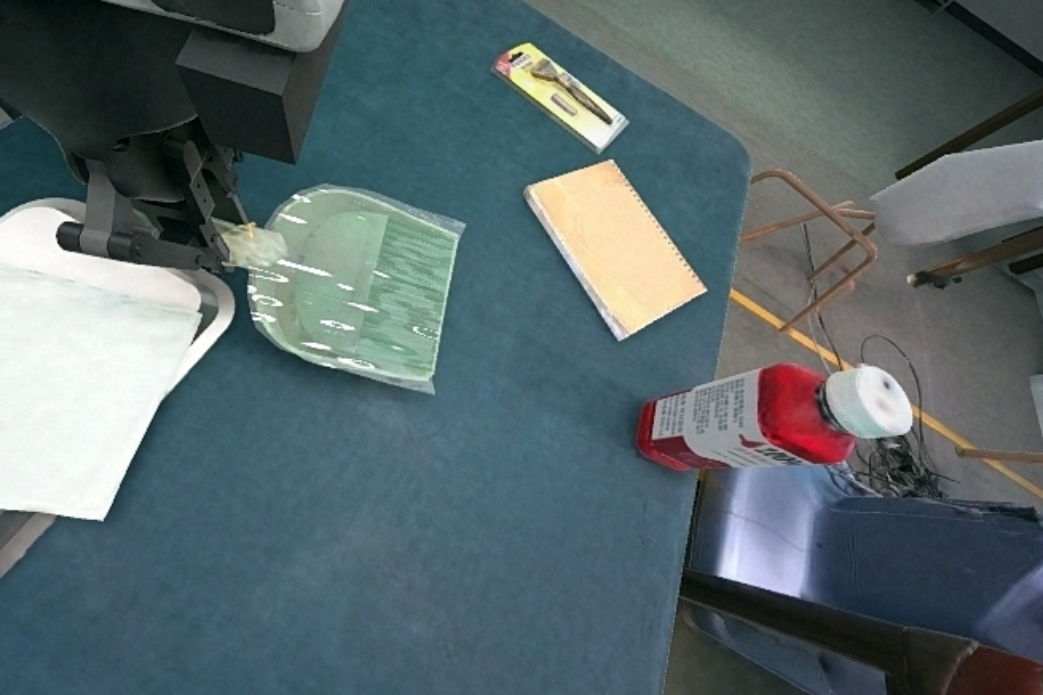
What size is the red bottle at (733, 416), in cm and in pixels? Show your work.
Actual span ≈ 15.2 cm
Endpoints: (639, 420), (832, 413)
Apparent span = √((832 − 639)² + (420 − 413)²) = 193 px
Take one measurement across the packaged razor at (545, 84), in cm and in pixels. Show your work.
Actual span ≈ 19.6 cm
Endpoints: (504, 52), (614, 138)
Apparent span = √((614 − 504)² + (138 − 52)²) = 140 px
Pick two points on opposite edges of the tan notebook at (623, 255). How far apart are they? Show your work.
Actual span ≈ 20.5 cm
Endpoints: (569, 173), (662, 315)
Apparent span = √((662 − 569)² + (315 − 173)²) = 170 px
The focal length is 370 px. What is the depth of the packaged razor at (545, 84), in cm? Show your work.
Distance = focal length × actual span ÷ apparent span = 370 × 19.6 ÷ 140 = 51.8 cm
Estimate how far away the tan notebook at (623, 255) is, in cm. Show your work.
Distance = focal length × actual span ÷ apparent span = 370 × 20.5 ÷ 170 = 44.6 cm
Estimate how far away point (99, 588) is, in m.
0.24
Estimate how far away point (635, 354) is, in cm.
41.2
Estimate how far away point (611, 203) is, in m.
0.47
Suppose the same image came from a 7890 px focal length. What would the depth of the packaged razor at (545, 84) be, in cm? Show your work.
Distance = focal length × actual span ÷ apparent span = 7890 × 19.6 ÷ 140 = 1104.6 cm
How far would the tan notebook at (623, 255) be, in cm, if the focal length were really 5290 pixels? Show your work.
Distance = focal length × actual span ÷ apparent span = 5290 × 20.5 ÷ 170 = 637.9 cm
